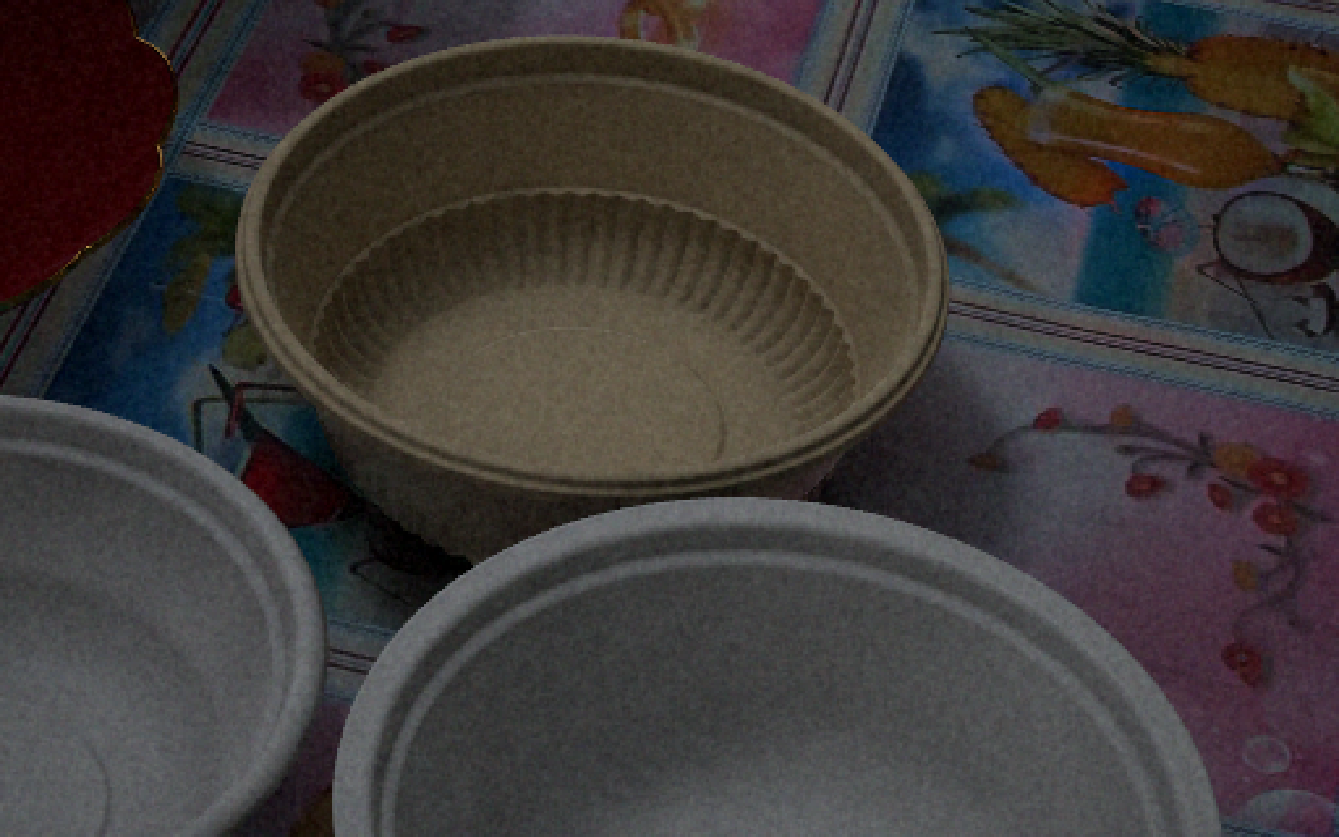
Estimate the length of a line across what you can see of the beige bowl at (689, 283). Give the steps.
Actual size ~ 14.5 cm
Edge pixels: (261, 344), (933, 217)
Apparent size = sqrt((933 - 261)**2 + (344 - 217)**2) = 684 px
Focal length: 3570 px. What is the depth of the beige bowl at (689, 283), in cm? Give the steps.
Depth = focal length * actual size / apparent size = 3570 * 14.5 / 684 = 75.7 cm
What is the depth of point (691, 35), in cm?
87.2
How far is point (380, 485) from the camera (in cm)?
71.7
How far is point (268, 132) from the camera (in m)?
0.833
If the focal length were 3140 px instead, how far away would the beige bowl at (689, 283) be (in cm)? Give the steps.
Depth = focal length * actual size / apparent size = 3140 * 14.5 / 684 = 66.6 cm
